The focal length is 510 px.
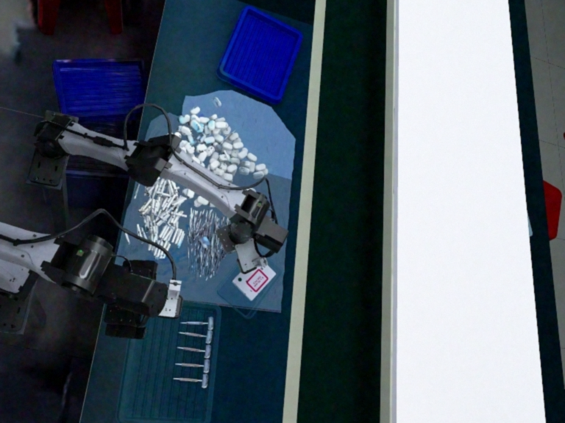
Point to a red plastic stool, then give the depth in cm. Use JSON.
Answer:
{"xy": [49, 7], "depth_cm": 206.7}

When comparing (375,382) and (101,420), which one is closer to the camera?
(101,420)

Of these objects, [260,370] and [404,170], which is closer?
[404,170]

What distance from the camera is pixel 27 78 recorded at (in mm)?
2112

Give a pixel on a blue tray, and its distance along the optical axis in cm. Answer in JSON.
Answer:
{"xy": [246, 67], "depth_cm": 160.1}

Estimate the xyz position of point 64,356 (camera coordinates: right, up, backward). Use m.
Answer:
(-0.741, -0.494, -1.739)

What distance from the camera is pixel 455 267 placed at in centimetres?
110.9

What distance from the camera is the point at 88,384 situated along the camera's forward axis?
1187 millimetres

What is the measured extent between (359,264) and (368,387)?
1.158 ft

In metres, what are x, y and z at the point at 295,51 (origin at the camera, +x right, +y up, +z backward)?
(0.042, 0.524, -1.667)

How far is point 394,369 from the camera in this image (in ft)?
3.26

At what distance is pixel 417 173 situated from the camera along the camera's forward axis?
115.2cm

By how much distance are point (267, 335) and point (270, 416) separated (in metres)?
0.20

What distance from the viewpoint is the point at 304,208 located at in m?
1.53

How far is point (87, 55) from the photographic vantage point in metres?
2.24

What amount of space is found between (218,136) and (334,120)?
1.367 feet

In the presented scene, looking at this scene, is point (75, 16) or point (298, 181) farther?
point (75, 16)

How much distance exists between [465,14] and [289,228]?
29.79 inches

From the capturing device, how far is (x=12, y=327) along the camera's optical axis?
45.32 inches
